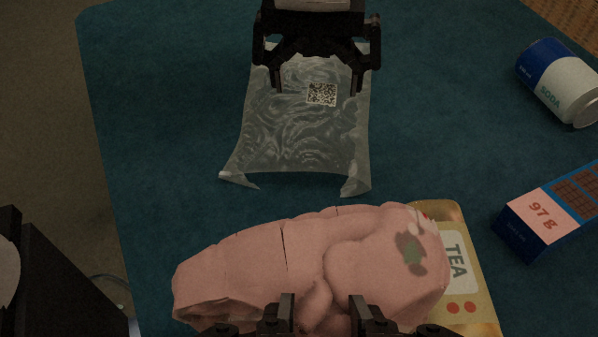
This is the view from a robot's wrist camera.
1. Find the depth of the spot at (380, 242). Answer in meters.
Somewhere near 0.208 m.
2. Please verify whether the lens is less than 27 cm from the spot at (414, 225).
yes
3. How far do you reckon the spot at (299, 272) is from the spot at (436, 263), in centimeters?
About 6.6 cm apart.
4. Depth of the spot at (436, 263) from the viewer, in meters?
That's 0.205 m.
